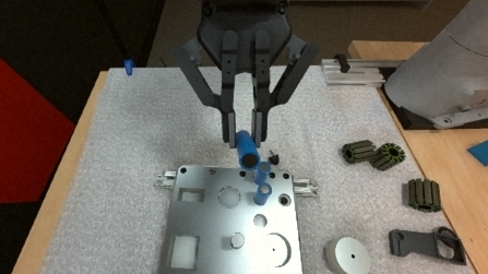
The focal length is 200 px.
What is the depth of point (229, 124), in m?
0.20
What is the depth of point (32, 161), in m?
0.67
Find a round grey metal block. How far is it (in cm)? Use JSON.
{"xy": [350, 249], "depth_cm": 29.1}
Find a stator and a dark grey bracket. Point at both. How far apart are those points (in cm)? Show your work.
Stator: pixel (417, 191), depth ~ 33.4 cm
Dark grey bracket: pixel (425, 240), depth ~ 30.9 cm
Gap in the image plane ~ 6.9 cm
Depth gap = 33.4 - 30.9 = 2.5 cm
Total distance = sqrt(gap in the image plane**2 + depth gap**2) = sqrt(6.9**2 + 2.5**2) = 7.3 cm
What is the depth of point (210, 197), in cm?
29.7
